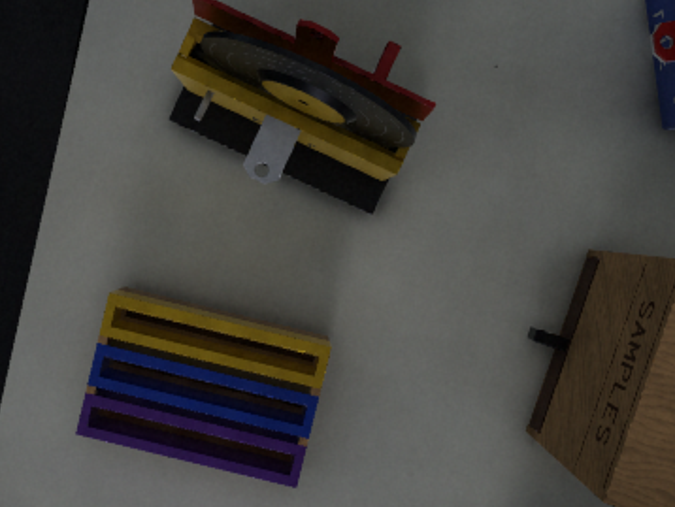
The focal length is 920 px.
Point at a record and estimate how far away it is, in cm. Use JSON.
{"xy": [310, 78], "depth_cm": 53.9}
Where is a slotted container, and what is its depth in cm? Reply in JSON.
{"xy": [159, 391], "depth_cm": 67.8}
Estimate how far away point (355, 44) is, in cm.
72.7
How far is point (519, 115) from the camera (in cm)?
72.8
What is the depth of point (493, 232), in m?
0.732
